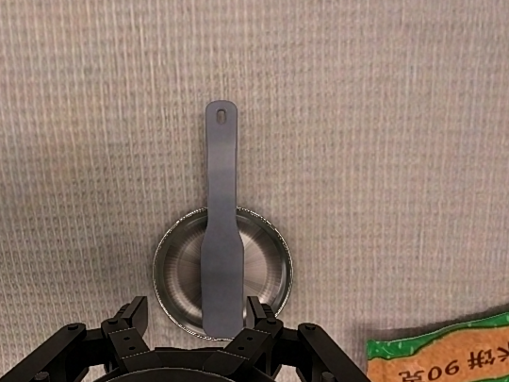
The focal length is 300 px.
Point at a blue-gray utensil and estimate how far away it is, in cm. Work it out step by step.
Location: (221, 316)
Edge pixels: (221, 99), (221, 338)
Size in pixels = 338 − 99 = 239 px
True size ≈ 20.7 cm
Distance = focal length × true size / size in pixels = 300 × 20.7 / 239 = 26.0 cm
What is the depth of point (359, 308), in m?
0.316
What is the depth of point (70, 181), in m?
0.296
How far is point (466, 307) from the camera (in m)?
0.313
